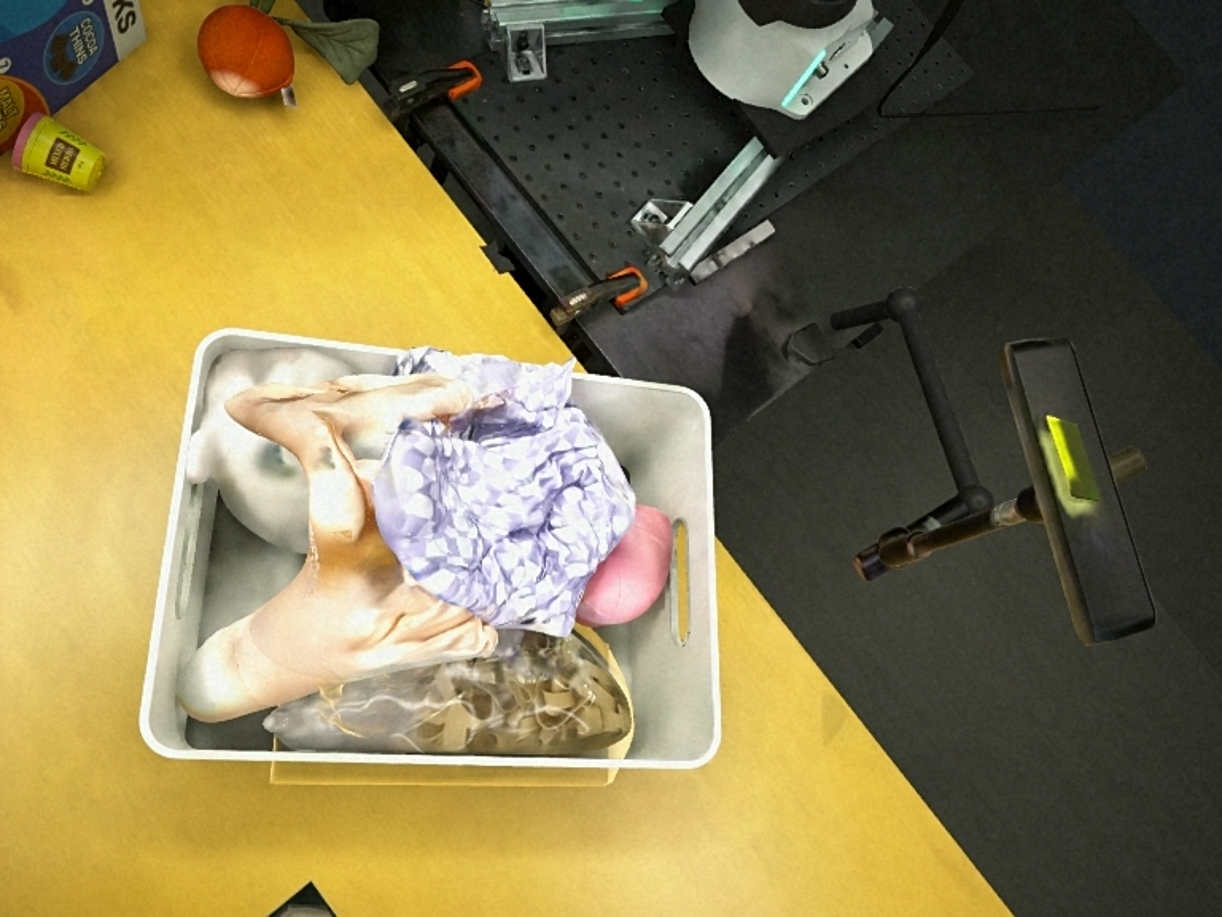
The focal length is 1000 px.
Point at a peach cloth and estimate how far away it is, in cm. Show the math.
Pixel: (366, 589)
Opposite edges: (308, 386), (338, 674)
Span in pixels = √((338 - 308)² + (674 - 386)²) = 290 px
True span ≈ 18.3 cm
Distance = focal length × true span / span in pixels = 1000 × 18.3 / 290 = 63.1 cm
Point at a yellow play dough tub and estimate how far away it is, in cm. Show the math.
Pixel: (43, 156)
Opposite edges: (53, 179), (75, 135)
Span in pixels = √((75 - 53)² + (179 - 135)²) = 49 px
True span ≈ 4.1 cm
Distance = focal length × true span / span in pixels = 1000 × 4.1 / 49 = 83.7 cm
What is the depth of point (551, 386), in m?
0.73
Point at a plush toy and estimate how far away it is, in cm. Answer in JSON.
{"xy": [253, 66], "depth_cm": 89.3}
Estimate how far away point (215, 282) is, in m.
0.88
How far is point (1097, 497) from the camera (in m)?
0.54
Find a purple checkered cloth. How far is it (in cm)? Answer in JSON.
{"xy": [471, 519], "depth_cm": 68.2}
